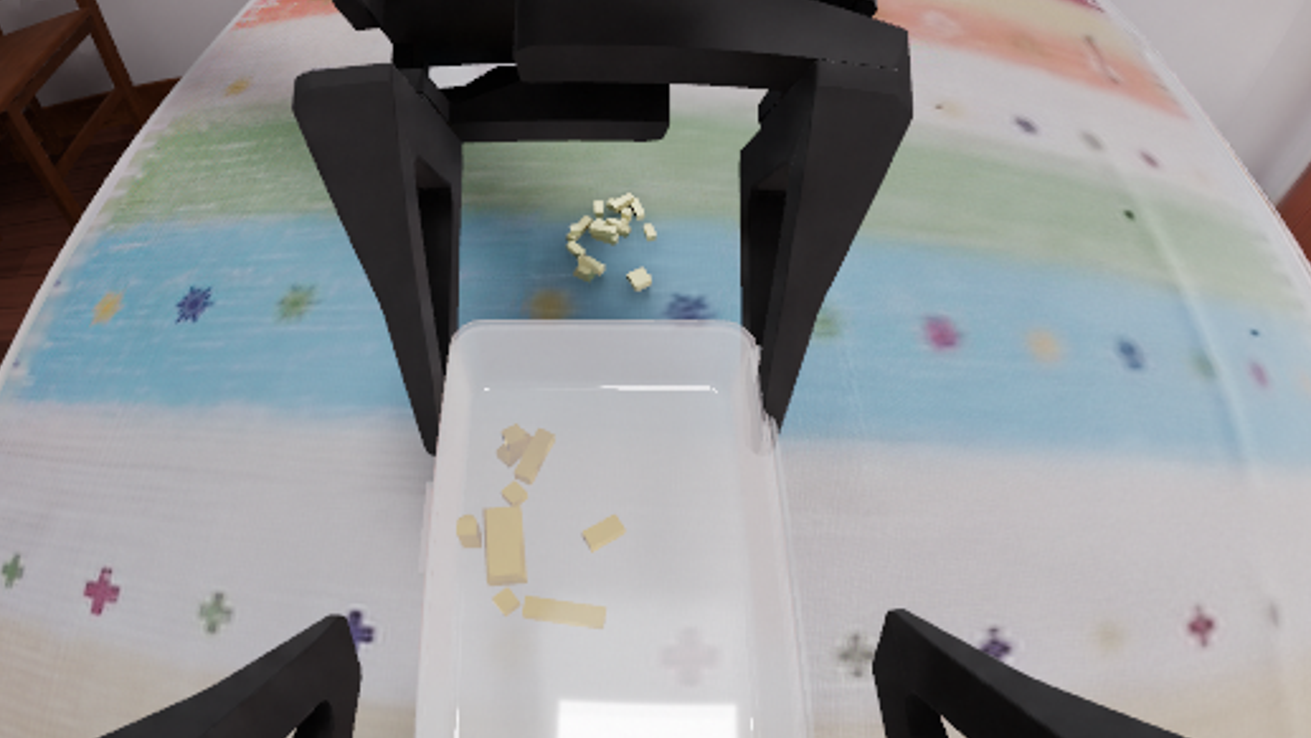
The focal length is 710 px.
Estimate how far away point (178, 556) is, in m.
0.239
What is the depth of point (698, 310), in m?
0.306
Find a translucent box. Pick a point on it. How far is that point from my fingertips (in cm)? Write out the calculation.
Where the fingertips would meet: pixel (618, 649), depth ~ 11.2 cm
Translucent box: pixel (584, 434), depth ~ 13.5 cm
Forward = object depth - fingertip depth = 13.5 - 11.2 = 2.3 cm
Right of the fingertips ~ -0.7 cm
Down from the fingertips ~ -3.5 cm
Distance = sqrt(forward**2 + right**2 + down**2) = sqrt(2.3**2 + (-0.7)**2 + (-3.5)**2) = 4.2 cm
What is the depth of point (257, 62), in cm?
41.1
